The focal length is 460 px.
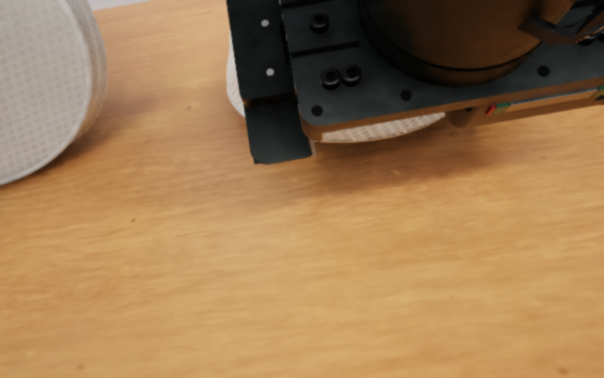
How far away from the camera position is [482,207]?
205 millimetres

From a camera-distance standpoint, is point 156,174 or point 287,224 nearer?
point 287,224

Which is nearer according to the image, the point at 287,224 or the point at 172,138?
the point at 287,224

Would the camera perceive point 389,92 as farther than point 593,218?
No

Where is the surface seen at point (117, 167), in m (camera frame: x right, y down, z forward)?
(-0.109, -0.013, 0.271)

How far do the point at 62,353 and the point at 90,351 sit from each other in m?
0.011

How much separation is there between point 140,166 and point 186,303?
0.109 m

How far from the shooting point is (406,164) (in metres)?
0.234

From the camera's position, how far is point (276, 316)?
0.589 feet

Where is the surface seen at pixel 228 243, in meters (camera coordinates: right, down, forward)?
(-0.034, 0.025, 0.212)

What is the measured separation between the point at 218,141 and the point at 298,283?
0.393 ft

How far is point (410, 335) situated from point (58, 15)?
220 millimetres

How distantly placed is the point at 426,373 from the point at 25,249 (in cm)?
19.8

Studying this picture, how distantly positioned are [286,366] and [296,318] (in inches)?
0.75

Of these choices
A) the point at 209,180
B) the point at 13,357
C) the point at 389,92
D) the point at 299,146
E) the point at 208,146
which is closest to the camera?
the point at 389,92

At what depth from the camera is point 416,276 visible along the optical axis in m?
0.183

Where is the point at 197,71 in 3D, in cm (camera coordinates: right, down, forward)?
(-8.0, -9.0, 35.0)

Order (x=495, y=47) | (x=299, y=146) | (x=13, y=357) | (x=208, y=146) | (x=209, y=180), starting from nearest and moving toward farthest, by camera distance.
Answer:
(x=495, y=47) → (x=299, y=146) → (x=13, y=357) → (x=209, y=180) → (x=208, y=146)

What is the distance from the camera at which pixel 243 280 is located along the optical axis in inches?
7.67

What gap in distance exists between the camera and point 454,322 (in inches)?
6.55

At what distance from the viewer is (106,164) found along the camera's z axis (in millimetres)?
275

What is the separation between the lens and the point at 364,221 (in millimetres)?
210

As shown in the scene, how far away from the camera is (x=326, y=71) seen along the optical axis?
132 millimetres
